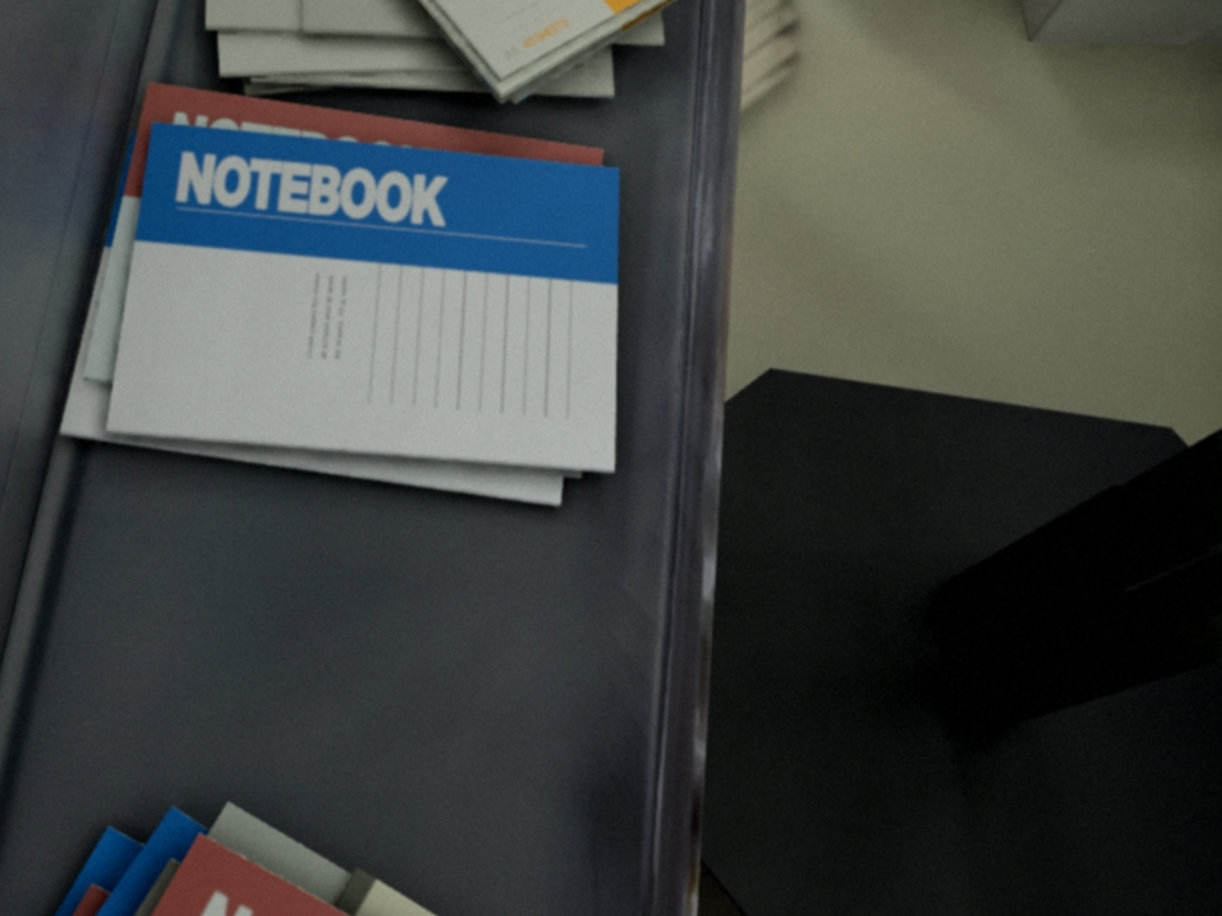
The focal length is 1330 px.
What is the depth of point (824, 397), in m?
1.525
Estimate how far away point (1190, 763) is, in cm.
143.2
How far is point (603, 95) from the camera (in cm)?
73.5
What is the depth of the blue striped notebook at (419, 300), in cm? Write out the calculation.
Actual span ≈ 24.7 cm
Edge pixels: (129, 277), (617, 316)
Span in the image = sqrt((617 - 129)^2 + (316 - 277)^2) = 490 px
Distance from the camera = focal length * actual span / span in the image = 1330 * 24.7 / 490 = 67.0 cm
